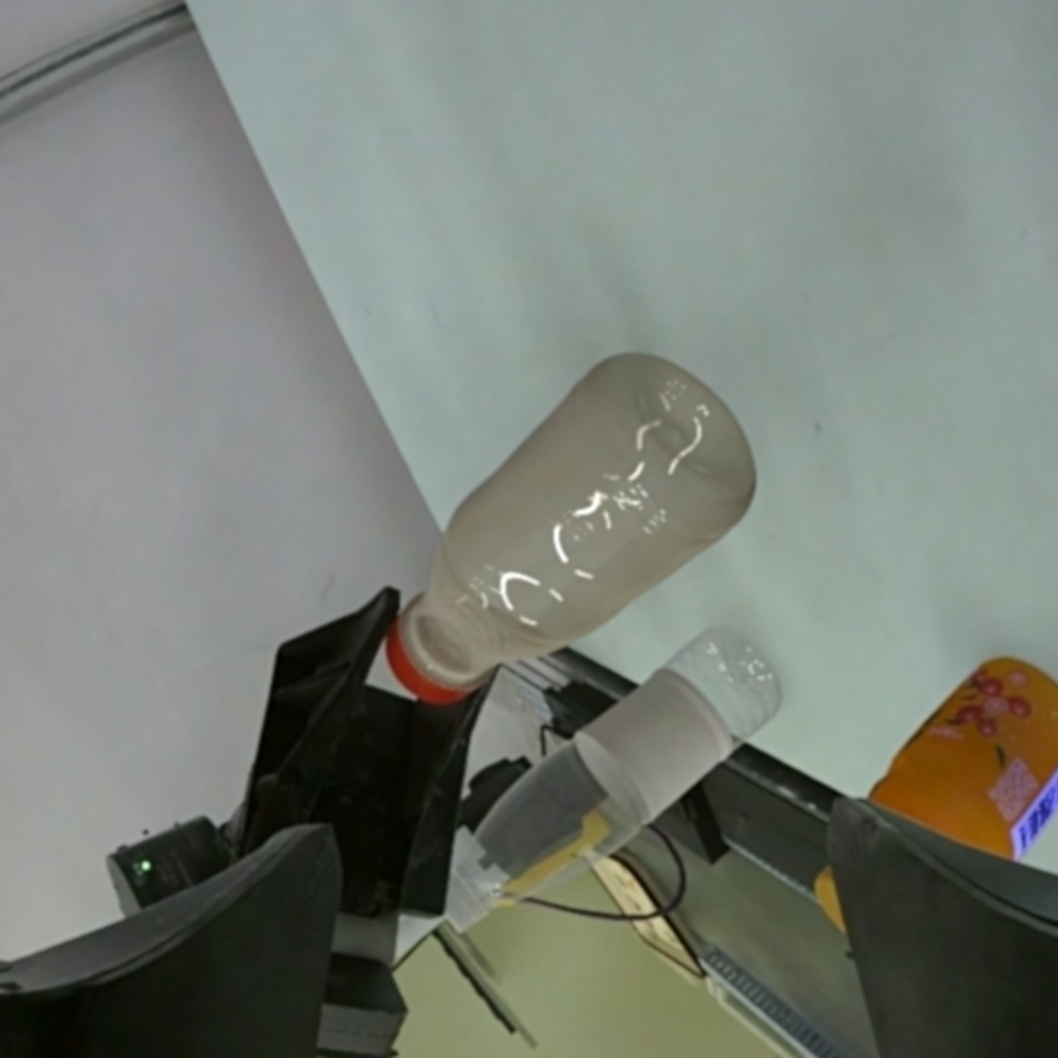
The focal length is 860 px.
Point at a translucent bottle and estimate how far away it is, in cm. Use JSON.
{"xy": [575, 477], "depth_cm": 21.2}
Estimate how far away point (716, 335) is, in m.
0.354
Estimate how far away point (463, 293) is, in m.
0.521
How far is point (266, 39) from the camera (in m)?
0.513
